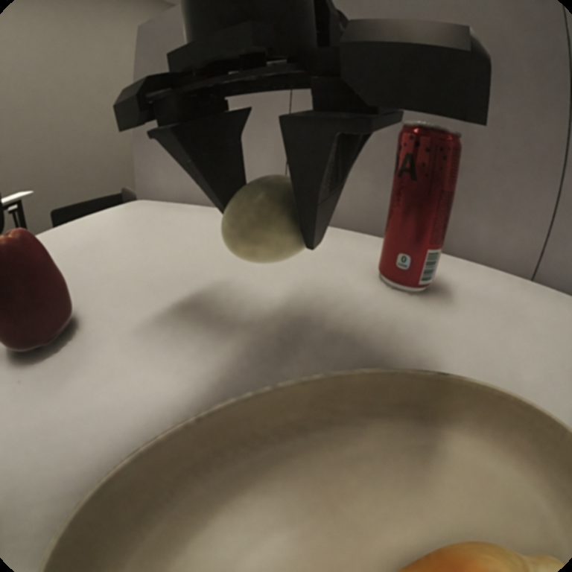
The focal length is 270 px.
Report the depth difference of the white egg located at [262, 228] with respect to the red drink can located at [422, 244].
-0.087m
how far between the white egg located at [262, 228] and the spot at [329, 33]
0.097m
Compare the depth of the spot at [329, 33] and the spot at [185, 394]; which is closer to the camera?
The spot at [329, 33]
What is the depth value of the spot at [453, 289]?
0.240m
